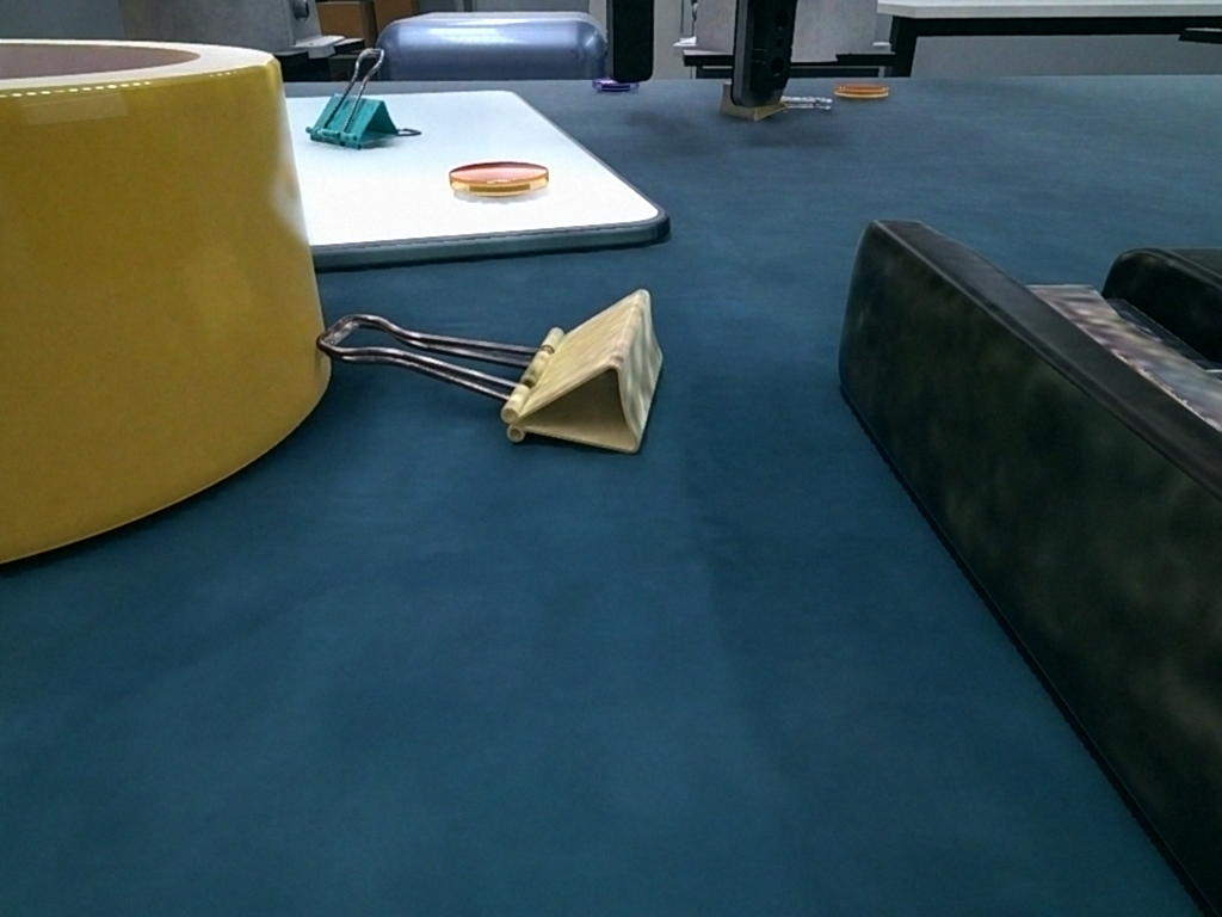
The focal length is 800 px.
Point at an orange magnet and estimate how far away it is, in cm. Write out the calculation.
Location: (519, 183)
Opposite edges: (448, 179), (548, 179)
Apparent size = 548 - 448 = 100 px
Physical size ≈ 2.9 cm
Distance from the camera = focal length * physical size / apparent size = 800 * 2.9 / 100 = 23.2 cm
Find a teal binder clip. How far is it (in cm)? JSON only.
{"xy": [335, 118], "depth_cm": 30.7}
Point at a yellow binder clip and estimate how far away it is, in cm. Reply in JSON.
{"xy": [582, 394], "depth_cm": 13.0}
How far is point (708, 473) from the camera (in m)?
0.114
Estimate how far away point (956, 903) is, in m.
0.061
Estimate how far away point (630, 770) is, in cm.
7.1
